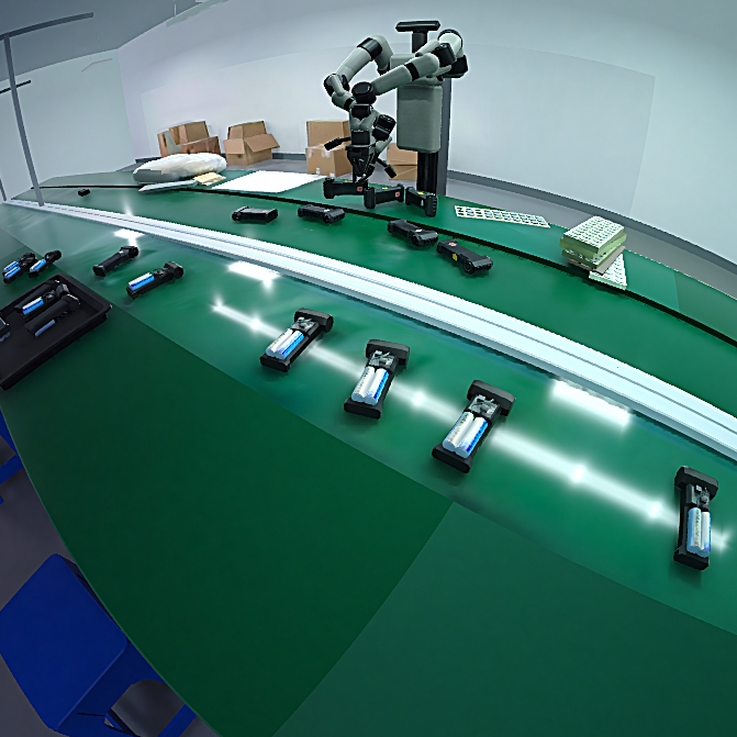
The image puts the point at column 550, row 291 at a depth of 889 mm.
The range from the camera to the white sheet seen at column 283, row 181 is 1620 mm.
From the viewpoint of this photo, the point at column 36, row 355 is 649 mm away.
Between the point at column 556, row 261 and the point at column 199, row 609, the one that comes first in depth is the point at column 199, row 609.
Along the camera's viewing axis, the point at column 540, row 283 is 917 mm out.
